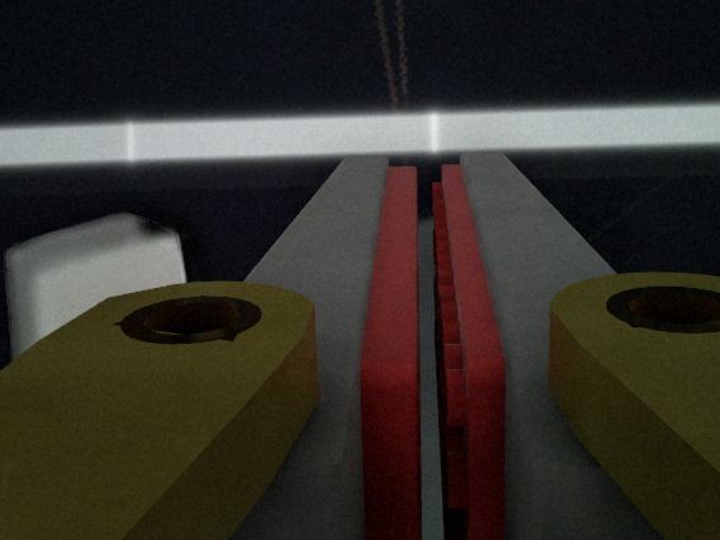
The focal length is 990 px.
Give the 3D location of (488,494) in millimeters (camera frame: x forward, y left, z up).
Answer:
(54, -7, -12)

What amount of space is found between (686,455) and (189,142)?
103 millimetres

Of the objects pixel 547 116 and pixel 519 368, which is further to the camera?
pixel 547 116

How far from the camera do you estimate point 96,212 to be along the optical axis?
12.5 cm

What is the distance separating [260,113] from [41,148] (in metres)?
0.03

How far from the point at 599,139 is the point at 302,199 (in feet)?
0.12

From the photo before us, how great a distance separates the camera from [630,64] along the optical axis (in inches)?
4.82

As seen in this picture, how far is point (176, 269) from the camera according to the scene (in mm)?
120

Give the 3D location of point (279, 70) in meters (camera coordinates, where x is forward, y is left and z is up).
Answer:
(0.125, 0.010, 0.025)

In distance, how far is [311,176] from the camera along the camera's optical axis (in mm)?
124

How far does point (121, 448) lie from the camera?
1.23 inches

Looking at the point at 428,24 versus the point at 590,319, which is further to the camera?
the point at 428,24

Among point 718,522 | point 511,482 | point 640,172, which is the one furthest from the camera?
point 640,172

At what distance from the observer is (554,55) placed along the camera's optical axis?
0.404ft

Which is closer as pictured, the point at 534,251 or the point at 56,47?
the point at 534,251

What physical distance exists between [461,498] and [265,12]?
0.283ft

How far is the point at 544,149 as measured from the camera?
12.2cm

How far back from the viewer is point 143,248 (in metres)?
0.12

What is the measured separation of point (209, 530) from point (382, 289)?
3.3 centimetres

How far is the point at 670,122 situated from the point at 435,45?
0.03 m

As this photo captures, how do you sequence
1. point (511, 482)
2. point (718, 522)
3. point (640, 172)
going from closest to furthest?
point (718, 522), point (511, 482), point (640, 172)

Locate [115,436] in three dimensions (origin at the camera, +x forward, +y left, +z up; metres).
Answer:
(0.032, 0.008, -0.005)

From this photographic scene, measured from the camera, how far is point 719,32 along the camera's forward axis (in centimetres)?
12.2
